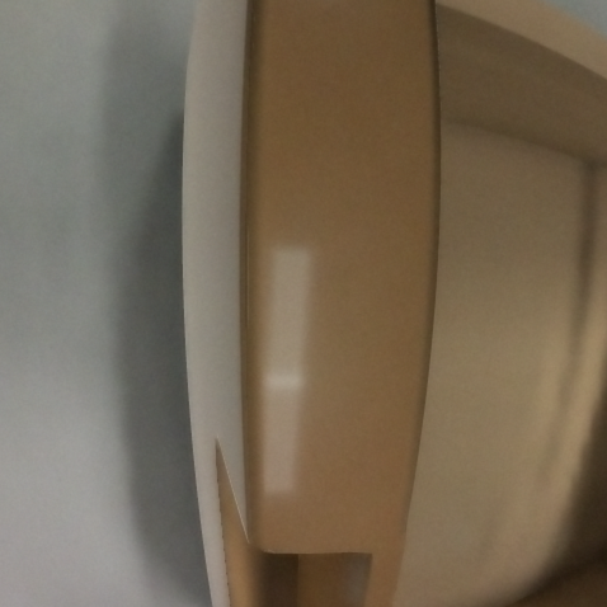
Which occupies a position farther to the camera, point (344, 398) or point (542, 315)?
point (542, 315)

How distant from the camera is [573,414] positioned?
0.607 ft

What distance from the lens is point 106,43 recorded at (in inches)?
6.23

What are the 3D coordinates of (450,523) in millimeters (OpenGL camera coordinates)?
(68, -100, -172)

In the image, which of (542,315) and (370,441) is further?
(542,315)

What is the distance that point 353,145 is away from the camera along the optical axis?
0.086 feet

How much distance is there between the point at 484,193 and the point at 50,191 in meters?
0.178

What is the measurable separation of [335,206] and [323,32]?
0.039 ft

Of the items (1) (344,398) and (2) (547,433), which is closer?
(1) (344,398)

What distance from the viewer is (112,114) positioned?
16.6 cm

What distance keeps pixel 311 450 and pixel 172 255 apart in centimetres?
16.9

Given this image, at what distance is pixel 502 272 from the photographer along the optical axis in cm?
15.6

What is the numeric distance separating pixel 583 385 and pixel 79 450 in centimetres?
25.4

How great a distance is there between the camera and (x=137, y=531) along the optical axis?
0.198 m

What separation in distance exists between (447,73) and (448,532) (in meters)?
0.185

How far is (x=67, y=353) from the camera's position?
0.176 m

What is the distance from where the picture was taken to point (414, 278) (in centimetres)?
2.9

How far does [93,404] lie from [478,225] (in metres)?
0.183

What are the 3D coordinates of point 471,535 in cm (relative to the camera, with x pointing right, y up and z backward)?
(8.3, -11.2, -17.9)

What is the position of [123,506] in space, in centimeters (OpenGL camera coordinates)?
(-9.4, -10.4, -19.4)

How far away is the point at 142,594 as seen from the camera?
20.5 cm
